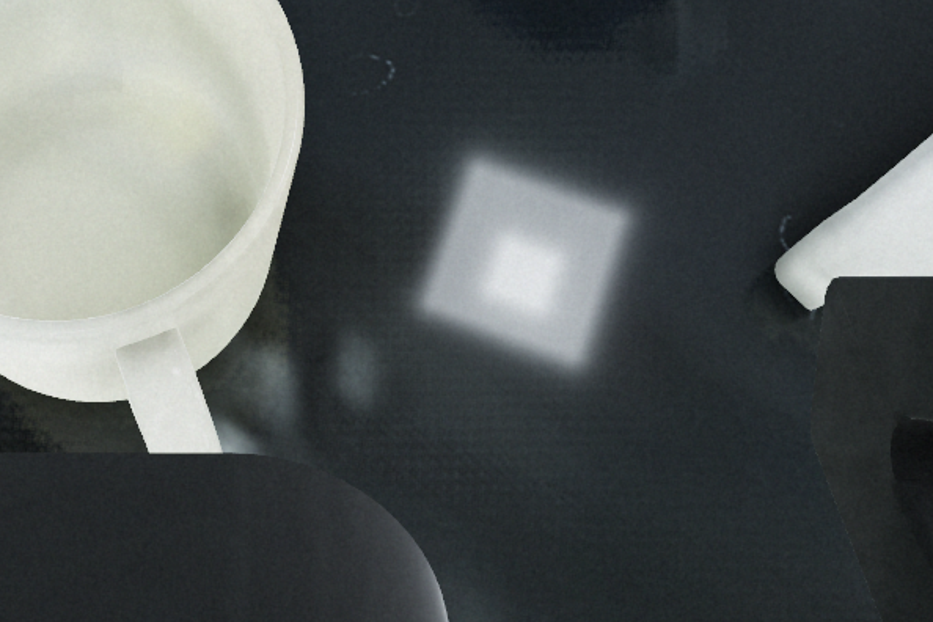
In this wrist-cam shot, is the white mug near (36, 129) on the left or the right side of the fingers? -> left
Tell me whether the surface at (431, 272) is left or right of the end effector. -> right
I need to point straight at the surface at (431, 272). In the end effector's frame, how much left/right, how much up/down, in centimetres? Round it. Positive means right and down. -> [4, 7]
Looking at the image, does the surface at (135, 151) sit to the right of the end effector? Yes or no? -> no
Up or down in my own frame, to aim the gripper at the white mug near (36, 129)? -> down
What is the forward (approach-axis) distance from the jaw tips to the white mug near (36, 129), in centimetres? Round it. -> 22
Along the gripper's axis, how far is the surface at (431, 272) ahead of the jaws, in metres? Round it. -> 0.21
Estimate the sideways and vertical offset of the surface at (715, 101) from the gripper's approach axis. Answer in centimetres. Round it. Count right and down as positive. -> [11, 4]
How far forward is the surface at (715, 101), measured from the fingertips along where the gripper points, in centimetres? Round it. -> 24
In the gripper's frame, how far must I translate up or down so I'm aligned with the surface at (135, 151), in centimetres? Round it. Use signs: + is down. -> 4
